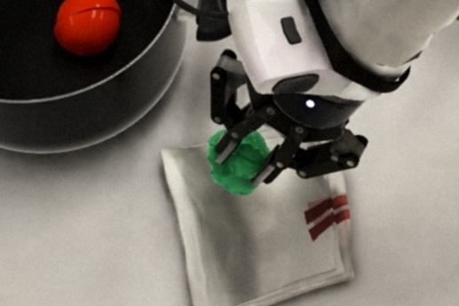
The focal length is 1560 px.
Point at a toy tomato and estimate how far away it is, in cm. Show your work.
Pixel: (98, 23)
Edge pixels: (57, 15), (118, 29)
Size in the image = sqrt((118 - 57)**2 + (29 - 15)**2) = 63 px
Physical size ~ 5.5 cm
Depth = focal length * physical size / size in the image = 1560 * 5.5 / 63 = 136.2 cm
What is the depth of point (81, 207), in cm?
132.5
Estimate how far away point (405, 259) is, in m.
1.275
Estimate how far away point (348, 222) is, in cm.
128.8
